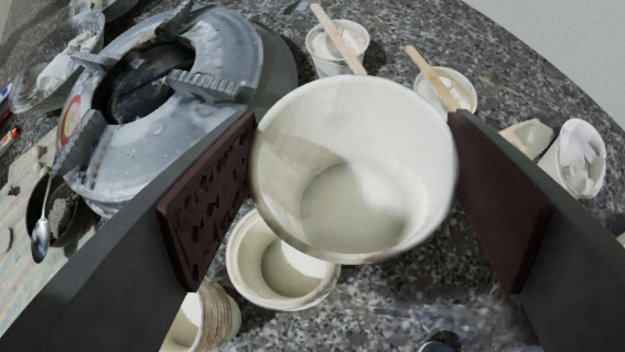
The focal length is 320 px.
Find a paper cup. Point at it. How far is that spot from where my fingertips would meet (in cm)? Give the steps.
Where the fingertips would meet: pixel (352, 140), depth ≈ 9.6 cm
Paper cup: pixel (375, 193), depth ≈ 12.3 cm
Forward = object depth - fingertip depth = 12.3 - 9.6 = 2.7 cm
Right of the fingertips ≈ 1.0 cm
Down from the fingertips ≈ 1.8 cm
Straight-line distance = √(forward² + right² + down²) = √(2.7² + 1.0² + 1.8²) = 3.4 cm
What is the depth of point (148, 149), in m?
0.203
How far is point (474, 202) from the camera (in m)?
0.070
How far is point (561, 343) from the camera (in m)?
0.034
